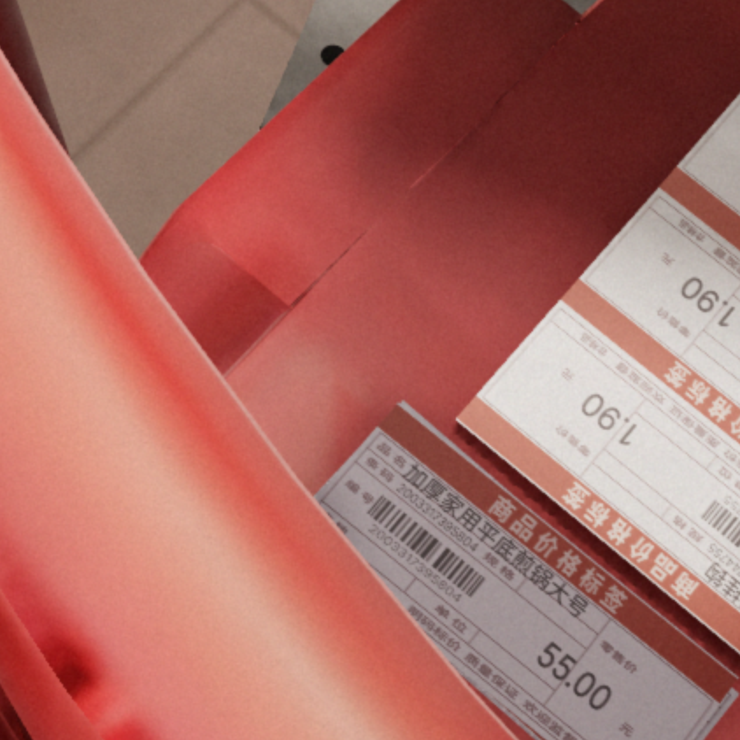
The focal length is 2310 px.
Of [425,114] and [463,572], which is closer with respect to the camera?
[463,572]

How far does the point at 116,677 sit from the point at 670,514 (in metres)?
0.32

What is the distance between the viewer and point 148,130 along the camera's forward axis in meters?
1.34

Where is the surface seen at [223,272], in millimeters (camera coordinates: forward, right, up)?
(514, -33, 22)

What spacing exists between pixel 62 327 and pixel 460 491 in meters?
0.29

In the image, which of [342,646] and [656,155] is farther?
[656,155]

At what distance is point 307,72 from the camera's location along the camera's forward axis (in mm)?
880

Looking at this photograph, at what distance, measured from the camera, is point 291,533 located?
20.0 cm

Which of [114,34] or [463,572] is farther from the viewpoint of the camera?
[114,34]

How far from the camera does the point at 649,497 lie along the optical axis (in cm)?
50.3

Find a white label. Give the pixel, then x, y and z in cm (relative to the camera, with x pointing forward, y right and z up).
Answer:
[516, 640], at (48.1, 3.1, -5.7)

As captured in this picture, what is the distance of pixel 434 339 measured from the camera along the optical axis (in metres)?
0.51

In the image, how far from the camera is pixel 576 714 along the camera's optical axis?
18.81 inches

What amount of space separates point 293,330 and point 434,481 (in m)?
0.05

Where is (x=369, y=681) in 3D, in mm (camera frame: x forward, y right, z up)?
(193, 0, -26)

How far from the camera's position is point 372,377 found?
0.51 meters

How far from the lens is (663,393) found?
0.51m

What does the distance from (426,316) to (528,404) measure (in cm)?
3.0
